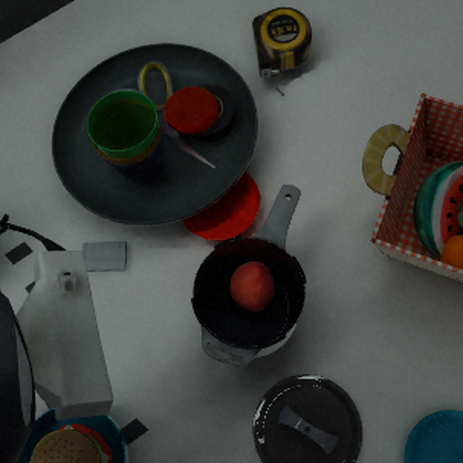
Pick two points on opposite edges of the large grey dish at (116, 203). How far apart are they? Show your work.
Actual span ~ 25.2 cm
Opposite edges: (51, 134), (258, 134)
Span in pixels = 258 - 51 = 207 px
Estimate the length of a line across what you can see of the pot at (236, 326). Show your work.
Actual span ~ 11.2 cm
Opposite edges: (194, 280), (303, 273)
Span in pixels = sqrt((303 - 194)**2 + (280 - 273)**2) = 109 px
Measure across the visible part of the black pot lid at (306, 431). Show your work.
Actual span ~ 11.3 cm
Opposite edges: (252, 431), (362, 431)
Span in pixels = 362 - 252 = 110 px
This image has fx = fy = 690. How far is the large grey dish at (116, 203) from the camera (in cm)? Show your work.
Distance = focal length * actual span / span in pixels = 690 * 25.2 / 207 = 84.0 cm
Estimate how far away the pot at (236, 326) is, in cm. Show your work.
Distance = focal length * actual span / span in pixels = 690 * 11.2 / 109 = 70.9 cm
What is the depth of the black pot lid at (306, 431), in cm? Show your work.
Distance = focal length * actual span / span in pixels = 690 * 11.3 / 110 = 70.9 cm
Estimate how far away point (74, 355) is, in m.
0.49
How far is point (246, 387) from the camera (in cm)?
73.6
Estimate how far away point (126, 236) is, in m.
0.81
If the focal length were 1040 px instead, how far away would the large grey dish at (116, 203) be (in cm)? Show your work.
Distance = focal length * actual span / span in pixels = 1040 * 25.2 / 207 = 126.6 cm
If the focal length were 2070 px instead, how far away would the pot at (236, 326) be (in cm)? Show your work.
Distance = focal length * actual span / span in pixels = 2070 * 11.2 / 109 = 212.7 cm
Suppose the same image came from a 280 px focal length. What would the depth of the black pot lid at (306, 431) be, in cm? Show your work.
Distance = focal length * actual span / span in pixels = 280 * 11.3 / 110 = 28.8 cm
